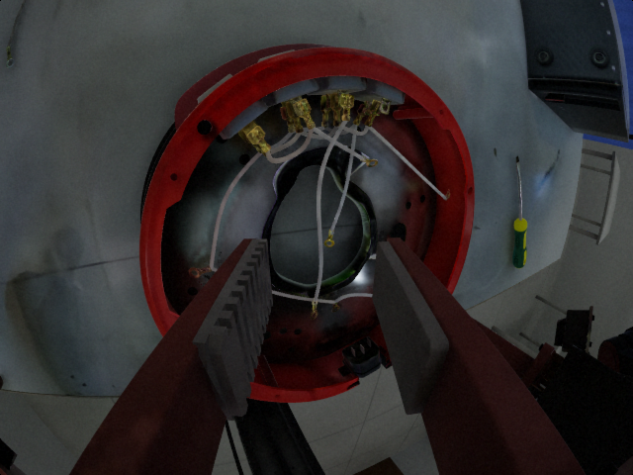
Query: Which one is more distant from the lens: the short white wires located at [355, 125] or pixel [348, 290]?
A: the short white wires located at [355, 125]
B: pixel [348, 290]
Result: B: pixel [348, 290]
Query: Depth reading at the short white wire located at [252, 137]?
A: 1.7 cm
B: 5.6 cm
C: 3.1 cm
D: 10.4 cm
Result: D: 10.4 cm
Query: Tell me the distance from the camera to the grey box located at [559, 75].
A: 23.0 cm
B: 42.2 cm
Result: A: 23.0 cm
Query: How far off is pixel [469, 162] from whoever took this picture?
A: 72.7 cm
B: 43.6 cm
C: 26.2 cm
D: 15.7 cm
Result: D: 15.7 cm
